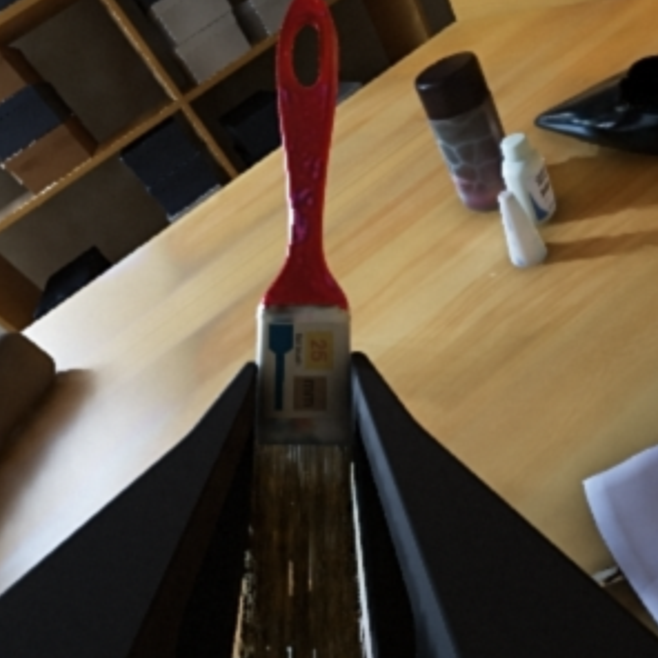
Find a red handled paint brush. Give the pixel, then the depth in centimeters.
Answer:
[305,399], 10.8 centimeters

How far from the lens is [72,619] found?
50 millimetres

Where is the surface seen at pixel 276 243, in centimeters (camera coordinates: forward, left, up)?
(51.1, 6.1, 11.5)

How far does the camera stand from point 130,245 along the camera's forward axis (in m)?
1.642

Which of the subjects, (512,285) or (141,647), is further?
(512,285)

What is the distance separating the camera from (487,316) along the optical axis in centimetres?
30.2

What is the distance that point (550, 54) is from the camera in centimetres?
48.2

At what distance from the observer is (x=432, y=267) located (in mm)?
356

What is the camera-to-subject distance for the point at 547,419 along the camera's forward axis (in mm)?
247

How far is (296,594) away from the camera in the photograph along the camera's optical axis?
108 mm

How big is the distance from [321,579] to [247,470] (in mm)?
27

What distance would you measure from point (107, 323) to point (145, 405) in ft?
0.734

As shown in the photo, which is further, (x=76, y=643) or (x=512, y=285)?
(x=512, y=285)

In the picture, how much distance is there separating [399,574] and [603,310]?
232 millimetres

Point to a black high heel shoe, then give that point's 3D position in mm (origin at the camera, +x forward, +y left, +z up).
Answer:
(639, 110), at (295, -221, 163)

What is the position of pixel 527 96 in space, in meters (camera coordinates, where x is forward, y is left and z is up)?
(0.447, -0.219, 0.264)

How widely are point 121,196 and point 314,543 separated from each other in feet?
5.608

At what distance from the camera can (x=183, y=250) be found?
2.098 ft
